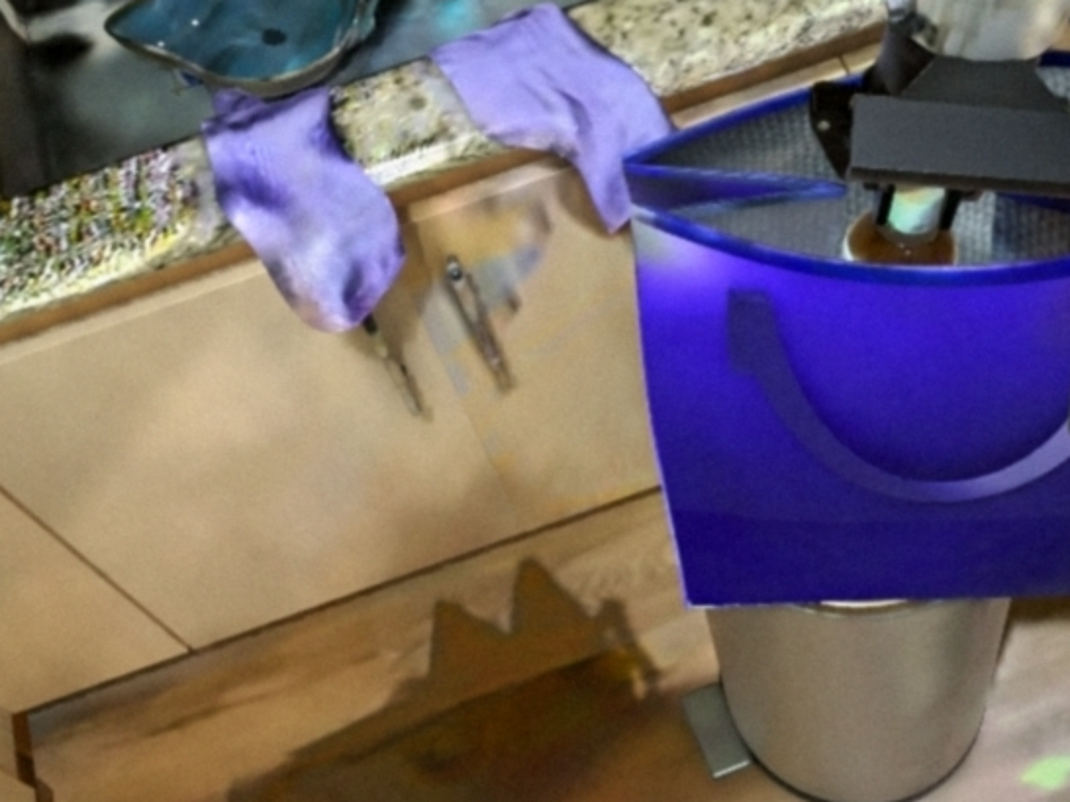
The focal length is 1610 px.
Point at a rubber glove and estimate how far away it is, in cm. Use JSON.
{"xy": [322, 228], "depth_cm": 115.6}
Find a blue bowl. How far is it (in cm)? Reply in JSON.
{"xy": [200, 18], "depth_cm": 142.1}
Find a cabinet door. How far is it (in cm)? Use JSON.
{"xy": [228, 408], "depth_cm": 142.2}
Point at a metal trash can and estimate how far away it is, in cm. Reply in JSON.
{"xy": [869, 734], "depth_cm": 146.5}
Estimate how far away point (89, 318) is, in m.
1.272
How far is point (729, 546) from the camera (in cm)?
112.2
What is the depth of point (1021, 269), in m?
0.857
